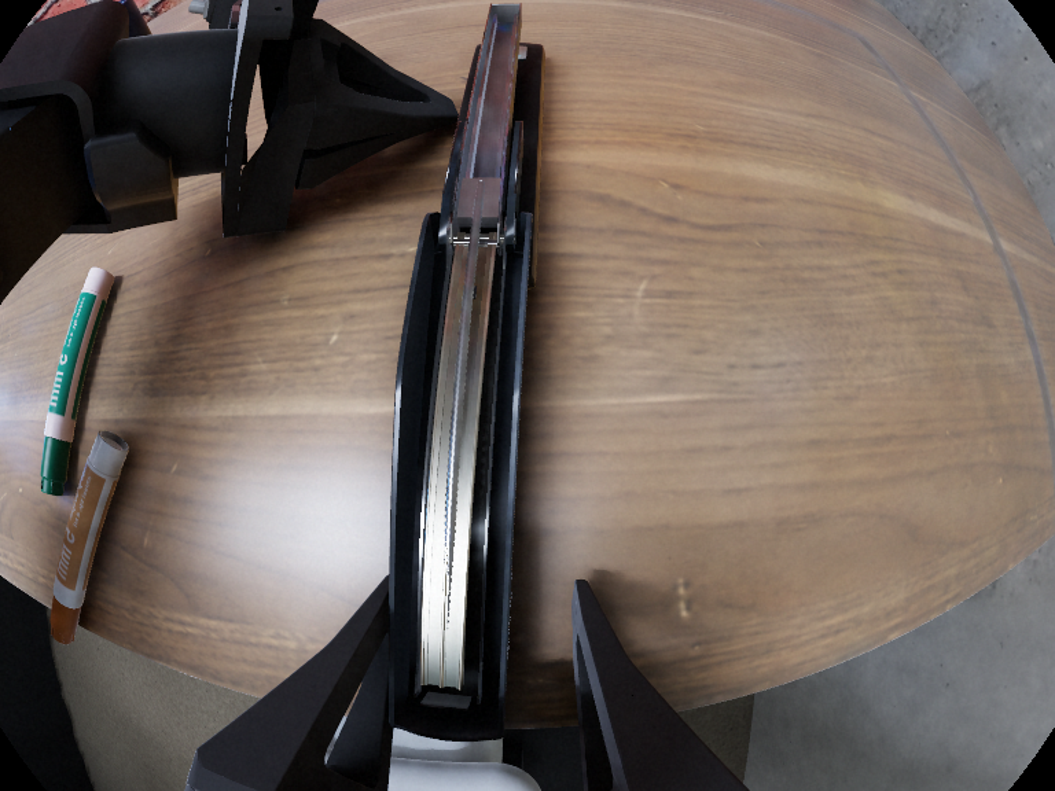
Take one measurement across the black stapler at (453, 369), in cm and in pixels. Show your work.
Real size ~ 3.2 cm
Endpoints: (397, 365), (521, 374)
Size in the image = sqrt((521 - 397)**2 + (374 - 365)**2) = 124 px
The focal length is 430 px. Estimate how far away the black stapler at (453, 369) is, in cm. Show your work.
Depth = focal length * real size / size in the image = 430 * 3.2 / 124 = 11.1 cm
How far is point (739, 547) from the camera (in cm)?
12.5
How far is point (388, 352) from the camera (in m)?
0.14
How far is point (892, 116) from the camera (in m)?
0.19
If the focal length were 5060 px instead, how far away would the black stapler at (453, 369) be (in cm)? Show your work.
Depth = focal length * real size / size in the image = 5060 * 3.2 / 124 = 130.6 cm
